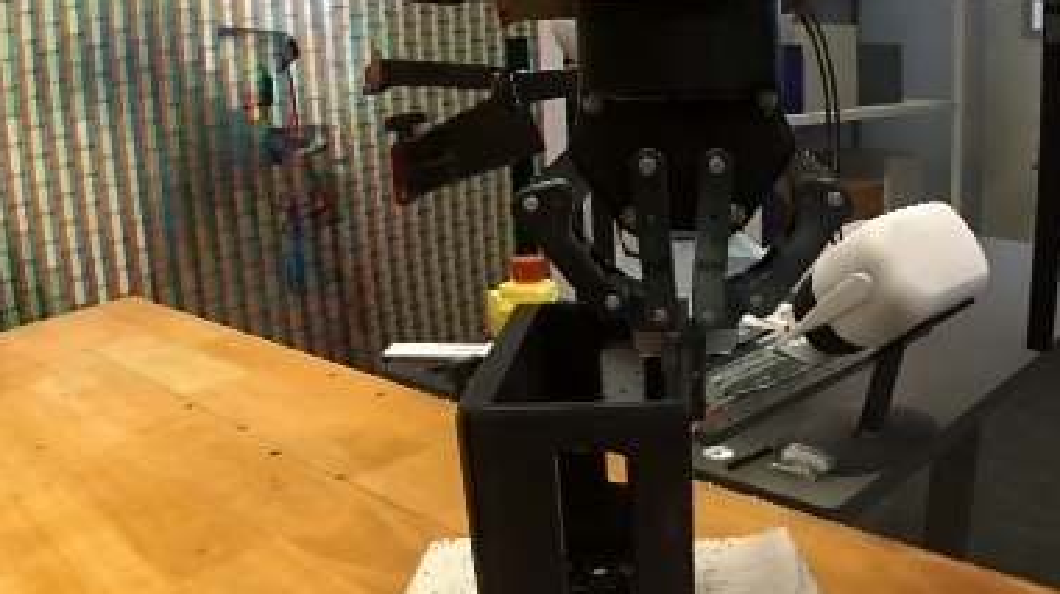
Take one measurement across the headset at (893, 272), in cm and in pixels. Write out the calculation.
Actual size: about 18.2 cm
Opposite edges: (785, 331), (970, 232)
Size in pixels = sqrt((970 - 785)^2 + (331 - 232)^2) = 210 px
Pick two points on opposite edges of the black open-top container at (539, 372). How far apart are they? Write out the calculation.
Actual size: about 7.9 cm
Opposite edges: (466, 515), (694, 511)
Size in pixels = sqrt((694 - 466)^2 + (515 - 511)^2) = 228 px
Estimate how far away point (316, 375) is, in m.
0.87
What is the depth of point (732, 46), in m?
0.32
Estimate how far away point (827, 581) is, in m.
0.51
